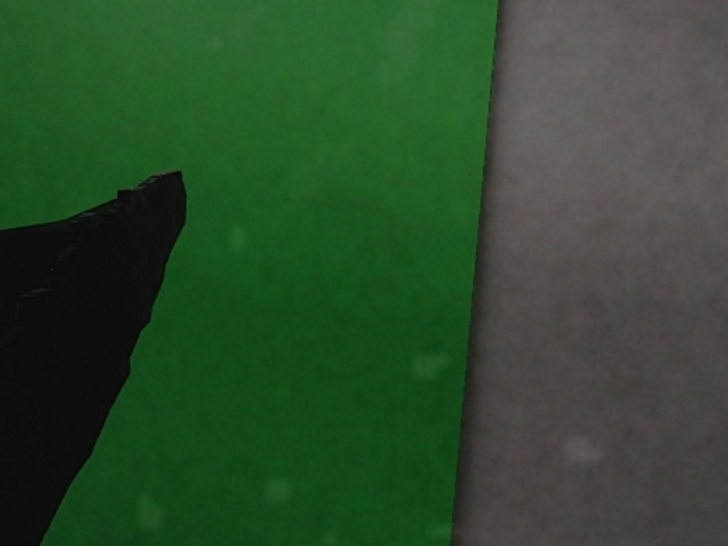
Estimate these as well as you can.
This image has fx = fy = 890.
- the spot at pixel <114, 214> z-depth: 0.102m.
- spatial distance the spot at pixel <269, 30> to the spot at pixel <70, 118>: 0.057m.
- the spot at pixel <149, 37>–the spot at pixel <381, 16> distance: 0.060m.
- Euclidean the spot at pixel <114, 214>–the spot at pixel <279, 329>: 0.140m.
